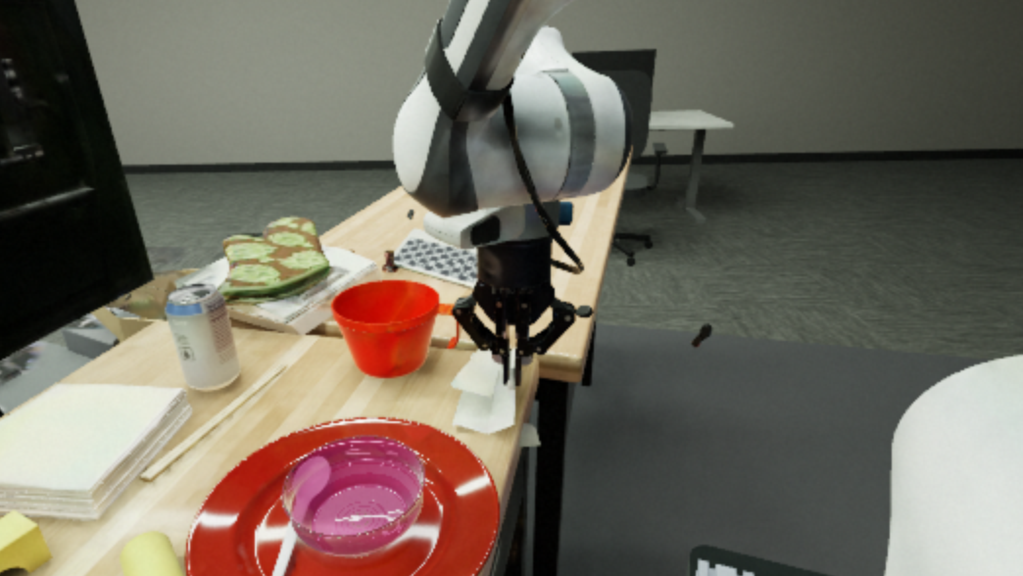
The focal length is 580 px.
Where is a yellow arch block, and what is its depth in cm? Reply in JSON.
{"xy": [20, 539], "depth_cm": 46.1}
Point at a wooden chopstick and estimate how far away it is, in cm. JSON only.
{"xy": [236, 406], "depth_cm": 66.9}
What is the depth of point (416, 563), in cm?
46.5
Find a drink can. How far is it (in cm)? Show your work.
Pixel: (202, 367)
Endpoints: (188, 284), (218, 389)
Apparent size = √((218 - 188)² + (389 - 284)²) = 109 px
Actual size ≈ 13.2 cm
Depth = focal length · actual size / apparent size = 580 · 13.2 / 109 = 70.2 cm
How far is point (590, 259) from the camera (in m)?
1.068
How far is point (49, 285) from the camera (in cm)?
118.3
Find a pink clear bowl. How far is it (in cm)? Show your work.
Pixel: (336, 518)
Endpoints: (282, 496), (422, 496)
Apparent size = 422 - 282 = 140 px
Actual size ≈ 11.8 cm
Depth = focal length · actual size / apparent size = 580 · 11.8 / 140 = 48.9 cm
